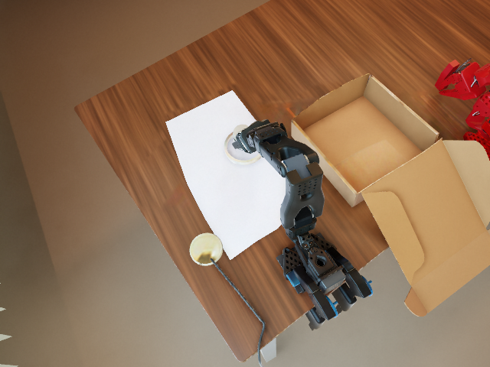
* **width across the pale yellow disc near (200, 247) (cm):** 6.5
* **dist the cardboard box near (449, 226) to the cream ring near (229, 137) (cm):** 49.1
